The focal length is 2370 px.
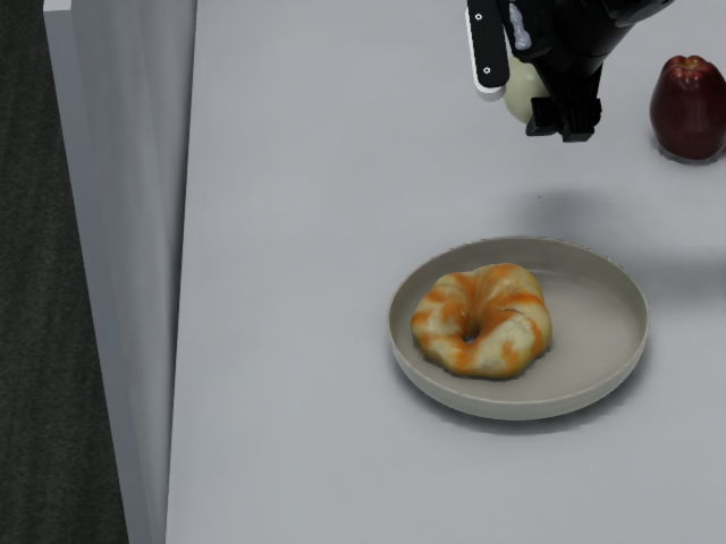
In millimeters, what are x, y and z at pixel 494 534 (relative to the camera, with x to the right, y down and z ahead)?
(95, 191, 1725)

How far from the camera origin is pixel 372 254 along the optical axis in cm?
199.6

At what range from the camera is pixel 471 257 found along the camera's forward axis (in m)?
1.951

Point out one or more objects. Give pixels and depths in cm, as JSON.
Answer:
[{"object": "dark red fruit", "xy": [678, 111], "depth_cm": 205.0}]

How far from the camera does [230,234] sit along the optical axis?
2.029m

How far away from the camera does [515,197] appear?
6.722 feet

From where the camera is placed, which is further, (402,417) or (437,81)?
(437,81)

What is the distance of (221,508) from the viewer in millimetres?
1762

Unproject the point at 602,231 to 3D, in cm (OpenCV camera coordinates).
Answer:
(20.2, -3.4, 200.4)

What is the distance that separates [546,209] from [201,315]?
1.036 feet

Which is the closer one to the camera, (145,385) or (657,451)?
(145,385)

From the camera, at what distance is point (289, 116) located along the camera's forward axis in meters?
2.166

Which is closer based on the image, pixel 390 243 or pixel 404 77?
pixel 390 243

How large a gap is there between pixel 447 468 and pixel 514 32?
332mm

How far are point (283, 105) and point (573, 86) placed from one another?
1.377 feet

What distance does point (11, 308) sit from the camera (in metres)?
3.175

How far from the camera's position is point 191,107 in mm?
2187

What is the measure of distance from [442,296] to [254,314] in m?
0.163
